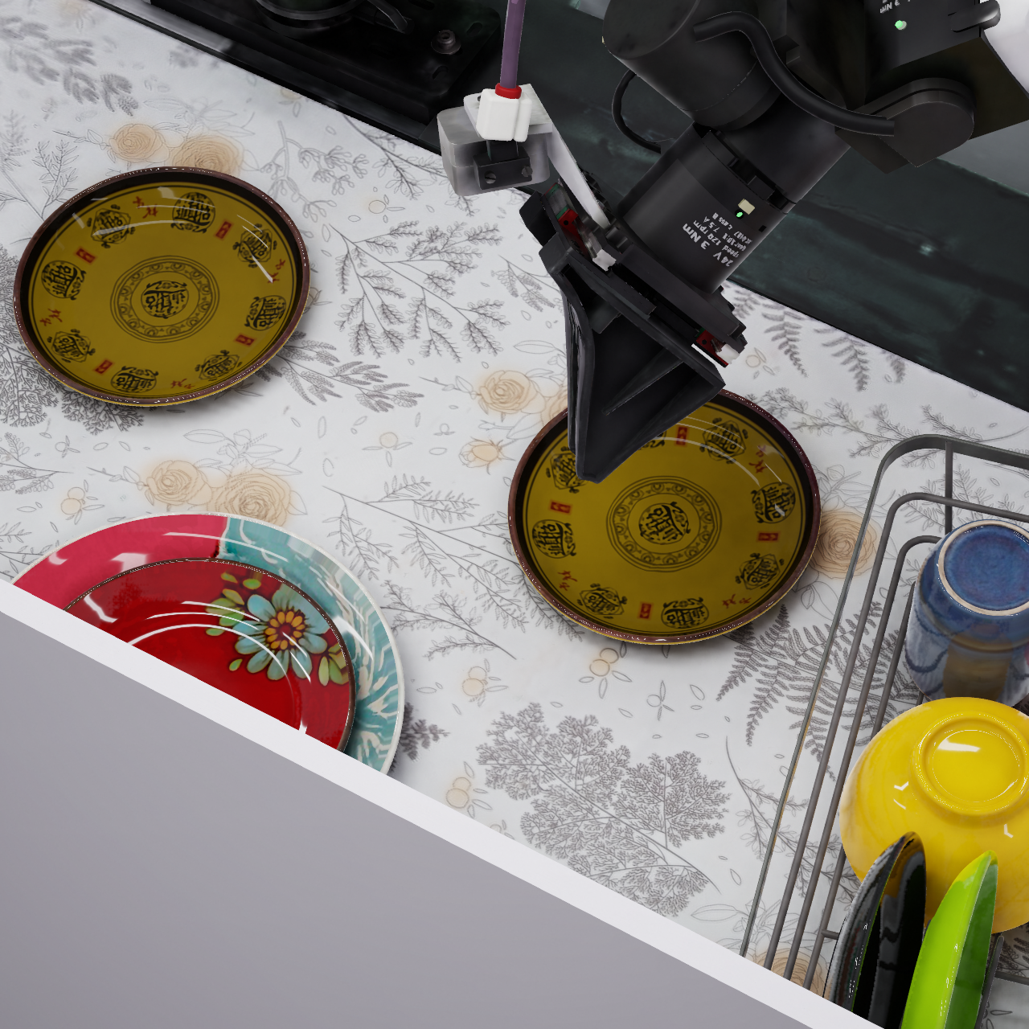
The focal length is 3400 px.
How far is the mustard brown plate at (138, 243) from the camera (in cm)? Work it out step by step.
Actual size ≈ 15.2 cm
Opposite edges: (16, 322), (307, 249)
Size in pixels = √((307 − 16)² + (322 − 249)²) = 300 px
Depth = focal length × actual size / size in pixels = 3400 × 15.2 / 300 = 172.3 cm
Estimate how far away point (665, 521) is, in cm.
165.8
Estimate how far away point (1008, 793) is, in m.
1.483
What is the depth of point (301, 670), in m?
1.606
